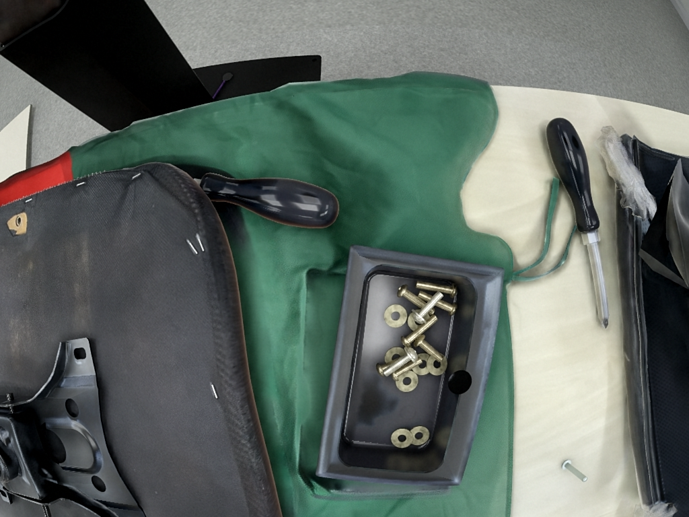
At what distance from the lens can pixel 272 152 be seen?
263mm

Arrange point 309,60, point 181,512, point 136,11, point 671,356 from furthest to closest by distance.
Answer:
point 309,60 → point 136,11 → point 671,356 → point 181,512

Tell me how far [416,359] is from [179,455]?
186mm

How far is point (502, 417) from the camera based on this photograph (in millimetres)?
241

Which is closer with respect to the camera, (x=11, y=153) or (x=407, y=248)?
(x=407, y=248)

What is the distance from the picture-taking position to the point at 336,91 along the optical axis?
268 millimetres

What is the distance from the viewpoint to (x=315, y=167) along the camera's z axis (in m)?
0.261

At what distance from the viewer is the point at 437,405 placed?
9.43 inches

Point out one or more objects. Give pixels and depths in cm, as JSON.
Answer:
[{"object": "black chair hardware", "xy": [23, 417], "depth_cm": 16.1}, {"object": "black-handled screwdriver", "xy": [573, 171], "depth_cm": 23.6}, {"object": "black screwdriver", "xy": [319, 213], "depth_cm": 22.6}]

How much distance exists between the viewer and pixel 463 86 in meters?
0.267

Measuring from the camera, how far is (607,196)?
0.848 ft

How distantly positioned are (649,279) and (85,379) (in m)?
0.509

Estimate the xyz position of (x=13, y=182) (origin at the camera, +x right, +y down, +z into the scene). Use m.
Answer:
(-0.426, -0.098, 0.269)

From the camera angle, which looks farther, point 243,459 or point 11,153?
point 11,153

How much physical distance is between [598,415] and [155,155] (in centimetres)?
49.9

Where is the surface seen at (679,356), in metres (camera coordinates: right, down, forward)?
(0.338, 0.099, 0.203)

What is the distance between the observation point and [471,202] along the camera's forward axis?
10.21 inches

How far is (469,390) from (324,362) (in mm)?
110
